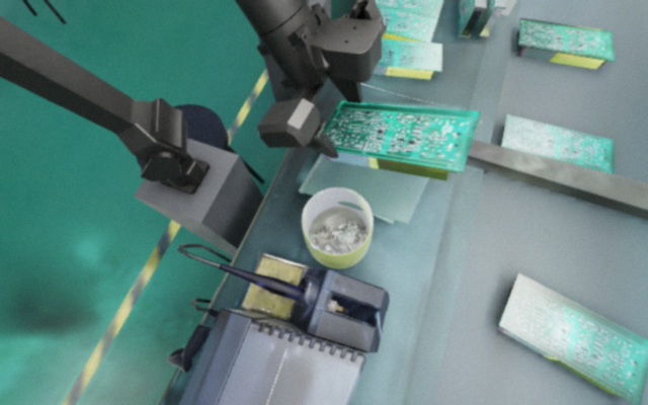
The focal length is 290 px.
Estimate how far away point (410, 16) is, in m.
0.622
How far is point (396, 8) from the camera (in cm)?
63.3
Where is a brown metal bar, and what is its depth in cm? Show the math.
Pixel: (629, 204)
Edges: (556, 192), (565, 162)
Size in the image = sqrt((565 - 556)^2 + (192 - 162)^2) = 31 px
True size: about 5.1 cm
Depth = focal length * true size / size in the image = 290 * 5.1 / 31 = 47.7 cm
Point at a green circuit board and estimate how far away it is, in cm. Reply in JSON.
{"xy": [430, 143], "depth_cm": 32.4}
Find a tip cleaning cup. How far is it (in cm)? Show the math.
Pixel: (338, 245)
Edges: (337, 187), (337, 268)
Size in the image = 268 - 187 = 81 px
True size: about 11.2 cm
Depth = focal length * true size / size in the image = 290 * 11.2 / 81 = 40.1 cm
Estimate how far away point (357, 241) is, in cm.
43.9
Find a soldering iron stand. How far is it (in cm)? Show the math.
Pixel: (323, 281)
Edges: (301, 296), (383, 322)
Size in the image = sqrt((383 - 301)^2 + (322 - 296)^2) = 86 px
True size: about 11.1 cm
Depth = focal length * true size / size in the image = 290 * 11.1 / 86 = 37.4 cm
